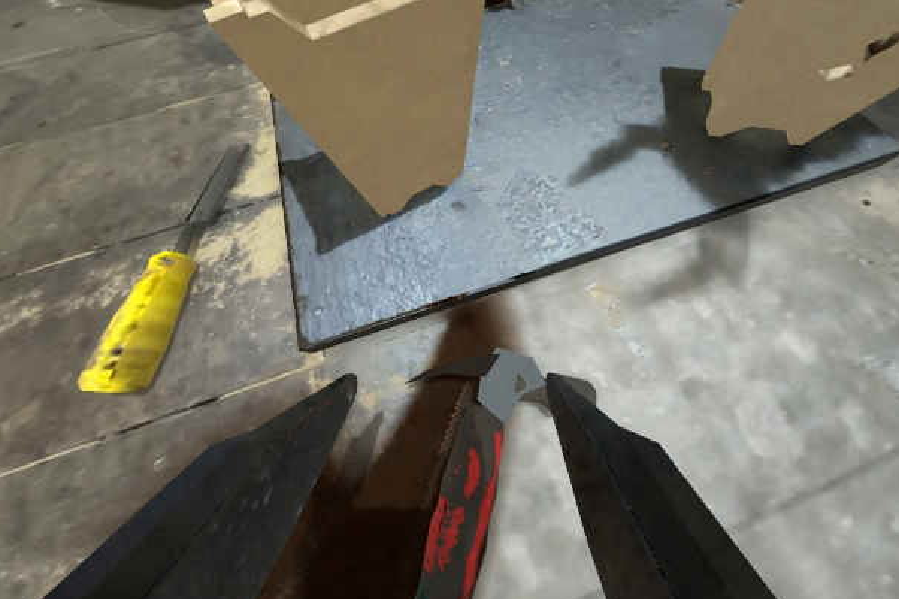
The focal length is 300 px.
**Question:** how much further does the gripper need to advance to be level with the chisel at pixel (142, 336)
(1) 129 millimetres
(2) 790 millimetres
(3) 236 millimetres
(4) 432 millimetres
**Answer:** 1

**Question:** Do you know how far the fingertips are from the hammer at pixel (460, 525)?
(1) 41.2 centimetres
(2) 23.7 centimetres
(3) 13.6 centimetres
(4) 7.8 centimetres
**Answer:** 3

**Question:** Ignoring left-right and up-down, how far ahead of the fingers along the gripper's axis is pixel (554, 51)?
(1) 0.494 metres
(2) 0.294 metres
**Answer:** 2

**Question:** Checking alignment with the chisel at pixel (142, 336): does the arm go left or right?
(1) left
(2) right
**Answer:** 1

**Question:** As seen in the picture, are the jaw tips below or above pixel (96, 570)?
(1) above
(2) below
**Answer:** 1

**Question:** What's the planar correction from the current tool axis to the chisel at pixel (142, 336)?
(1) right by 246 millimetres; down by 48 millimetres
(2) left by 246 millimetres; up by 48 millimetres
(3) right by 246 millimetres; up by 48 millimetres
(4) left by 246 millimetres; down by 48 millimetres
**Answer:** 4

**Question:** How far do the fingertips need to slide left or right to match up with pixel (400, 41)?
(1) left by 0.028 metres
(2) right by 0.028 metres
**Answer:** 1

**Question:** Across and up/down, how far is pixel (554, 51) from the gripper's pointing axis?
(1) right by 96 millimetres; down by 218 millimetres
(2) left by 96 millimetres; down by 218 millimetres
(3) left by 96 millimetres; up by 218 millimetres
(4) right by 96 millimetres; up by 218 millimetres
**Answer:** 4

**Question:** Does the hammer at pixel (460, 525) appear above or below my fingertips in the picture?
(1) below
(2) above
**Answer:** 1

